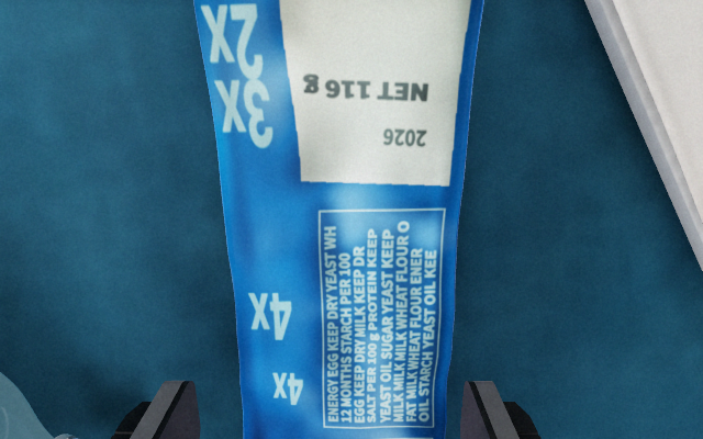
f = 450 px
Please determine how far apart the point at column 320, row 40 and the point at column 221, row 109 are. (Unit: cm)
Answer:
2.3 centimeters.
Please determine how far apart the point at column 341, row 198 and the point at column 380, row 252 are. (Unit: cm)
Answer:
1.5 centimeters.
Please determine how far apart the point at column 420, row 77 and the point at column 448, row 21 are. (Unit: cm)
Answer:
1.1 centimeters.
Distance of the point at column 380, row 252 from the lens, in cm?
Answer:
9.7 centimeters.
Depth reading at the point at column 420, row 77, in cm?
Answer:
8.5 centimeters.
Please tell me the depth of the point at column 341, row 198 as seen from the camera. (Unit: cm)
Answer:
9.3 centimeters.
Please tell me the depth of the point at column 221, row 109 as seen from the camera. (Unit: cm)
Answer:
8.7 centimeters.
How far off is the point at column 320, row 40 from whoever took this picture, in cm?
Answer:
8.3 centimeters.
